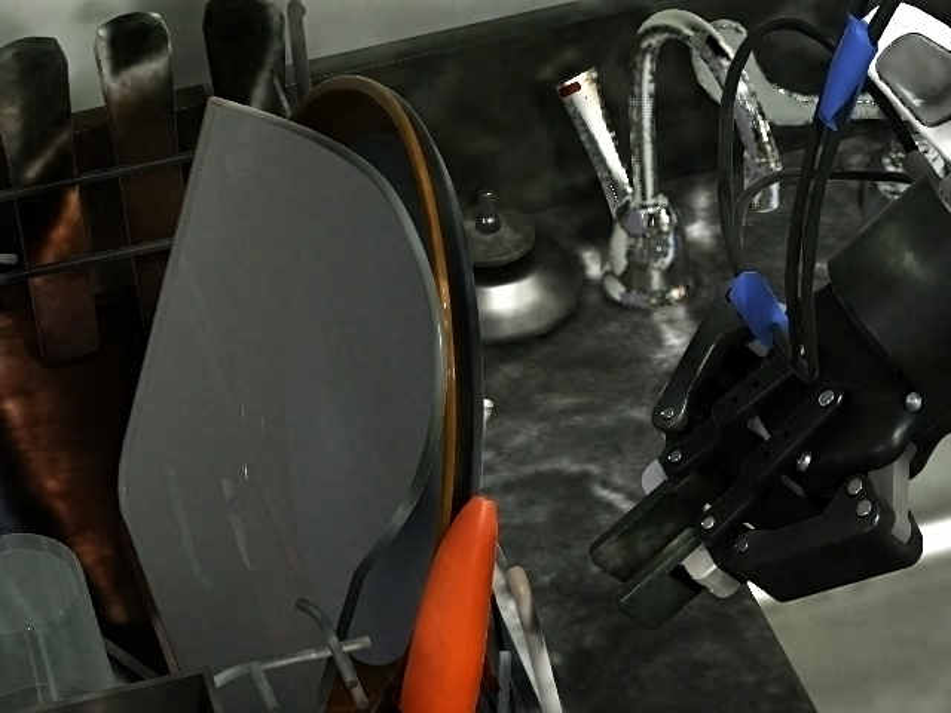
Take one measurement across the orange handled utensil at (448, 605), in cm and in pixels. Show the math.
Real size ~ 2.4 cm
Edge pixels: (420, 600), (488, 613)
Apparent size = sqrt((488 - 420)**2 + (613 - 600)**2) = 69 px
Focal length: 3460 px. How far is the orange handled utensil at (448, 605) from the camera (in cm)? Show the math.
Depth = focal length * real size / apparent size = 3460 * 2.4 / 69 = 120.3 cm
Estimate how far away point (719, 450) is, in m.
1.164
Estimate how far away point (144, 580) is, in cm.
140.4
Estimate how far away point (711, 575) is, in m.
1.144
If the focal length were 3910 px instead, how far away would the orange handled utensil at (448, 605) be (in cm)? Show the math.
Depth = focal length * real size / apparent size = 3910 * 2.4 / 69 = 136.0 cm
